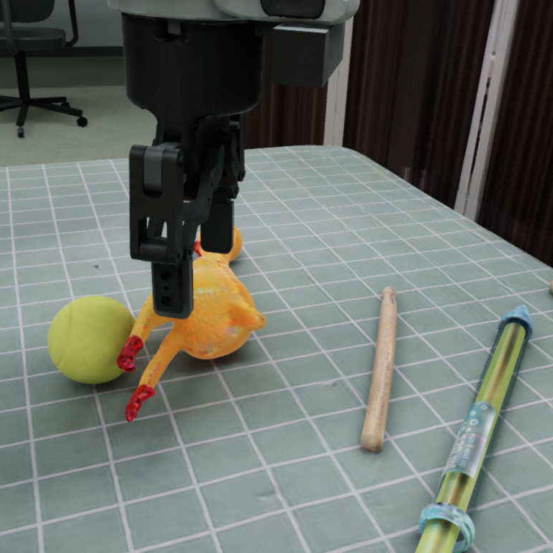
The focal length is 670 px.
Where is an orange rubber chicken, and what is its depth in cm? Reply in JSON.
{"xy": [232, 307], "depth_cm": 53.0}
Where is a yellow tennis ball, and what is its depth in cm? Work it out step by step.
Position in the image: (83, 322)
Opposite edges: (79, 382), (98, 296)
Apparent size = √((98 − 79)² + (382 − 296)²) = 88 px
Real size ≈ 6.5 cm
Distance from the camera = focal length × real size / apparent size = 670 × 6.5 / 88 = 49.5 cm
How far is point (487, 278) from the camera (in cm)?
72.1
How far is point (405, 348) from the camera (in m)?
0.590
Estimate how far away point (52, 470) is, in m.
0.435
